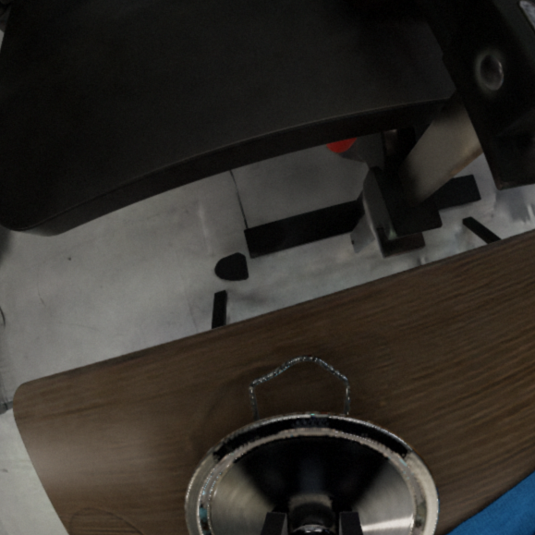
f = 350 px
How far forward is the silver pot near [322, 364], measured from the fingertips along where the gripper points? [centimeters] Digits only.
2.0

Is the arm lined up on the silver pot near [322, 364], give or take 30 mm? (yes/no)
no

